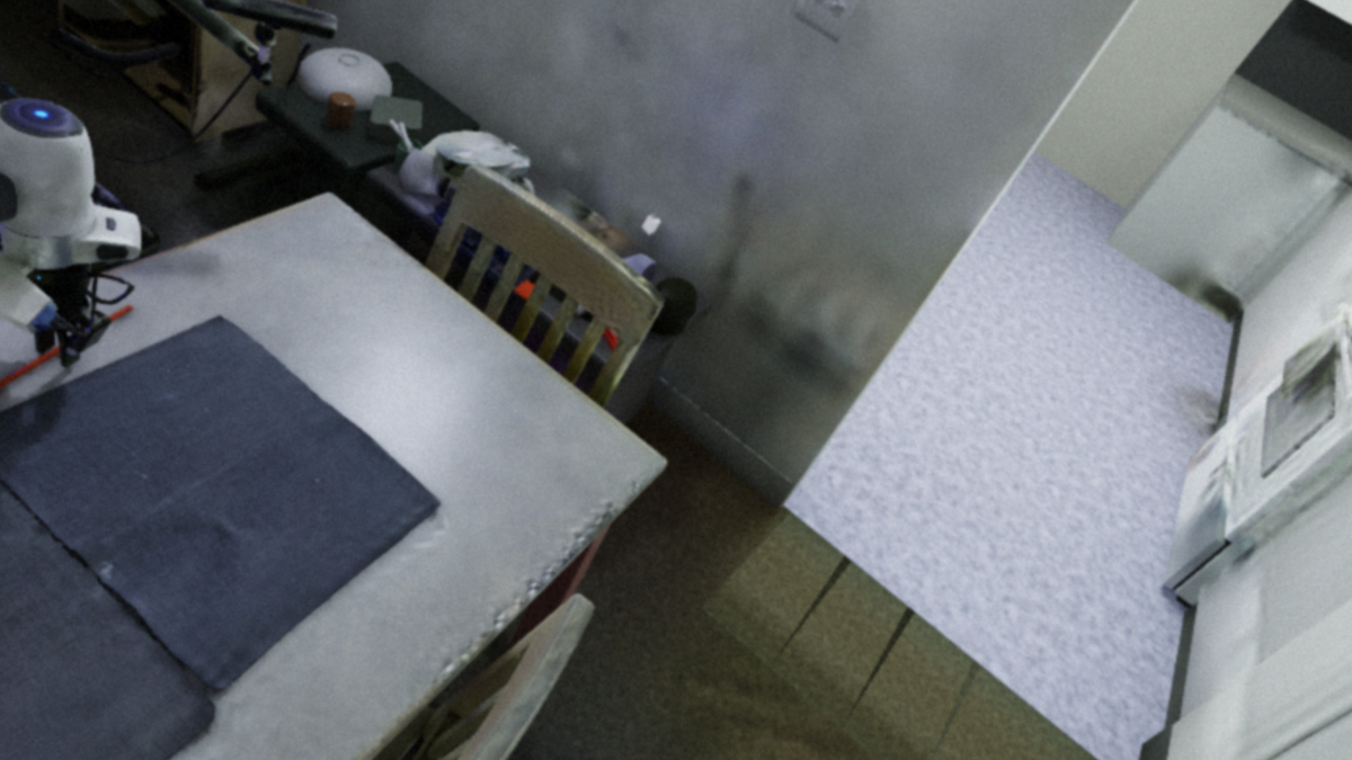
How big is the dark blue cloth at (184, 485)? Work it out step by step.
Physical size ~ 33.8 cm
Edges: (96, 575), (294, 375)
Size in the image = sqrt((294 - 96)**2 + (575 - 375)**2) = 281 px
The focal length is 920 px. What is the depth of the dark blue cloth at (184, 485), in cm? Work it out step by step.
Depth = focal length * physical size / size in the image = 920 * 33.8 / 281 = 110.7 cm
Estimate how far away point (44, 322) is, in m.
0.980
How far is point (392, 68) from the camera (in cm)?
251.4
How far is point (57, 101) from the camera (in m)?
2.569
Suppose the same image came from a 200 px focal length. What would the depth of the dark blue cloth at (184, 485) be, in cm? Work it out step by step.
Depth = focal length * physical size / size in the image = 200 * 33.8 / 281 = 24.1 cm
